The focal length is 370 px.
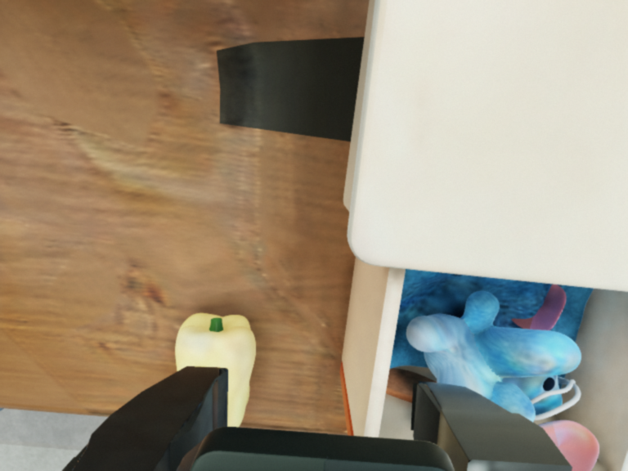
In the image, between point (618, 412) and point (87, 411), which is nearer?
point (618, 412)

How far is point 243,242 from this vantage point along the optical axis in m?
0.22

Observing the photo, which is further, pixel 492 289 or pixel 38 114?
pixel 38 114

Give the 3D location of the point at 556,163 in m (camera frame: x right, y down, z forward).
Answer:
(0.071, -0.021, 0.110)

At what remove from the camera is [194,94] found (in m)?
0.20

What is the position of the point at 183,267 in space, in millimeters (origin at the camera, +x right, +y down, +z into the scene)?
(-77, 19, 220)

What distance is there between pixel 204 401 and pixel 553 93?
0.12 m

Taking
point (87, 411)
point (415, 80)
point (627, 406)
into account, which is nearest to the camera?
point (415, 80)

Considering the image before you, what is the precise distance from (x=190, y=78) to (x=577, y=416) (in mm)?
256

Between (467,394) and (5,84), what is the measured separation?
25.9 cm

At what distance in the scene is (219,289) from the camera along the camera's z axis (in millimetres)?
223

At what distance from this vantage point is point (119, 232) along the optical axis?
21.6 centimetres

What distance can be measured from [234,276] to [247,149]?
74 mm

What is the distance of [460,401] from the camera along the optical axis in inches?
3.29

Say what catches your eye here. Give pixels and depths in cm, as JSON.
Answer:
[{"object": "small blue plush elephant", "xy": [526, 371], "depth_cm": 14.4}]

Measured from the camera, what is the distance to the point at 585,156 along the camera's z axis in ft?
0.36

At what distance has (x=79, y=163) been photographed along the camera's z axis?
208 mm

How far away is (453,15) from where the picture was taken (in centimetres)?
10.2
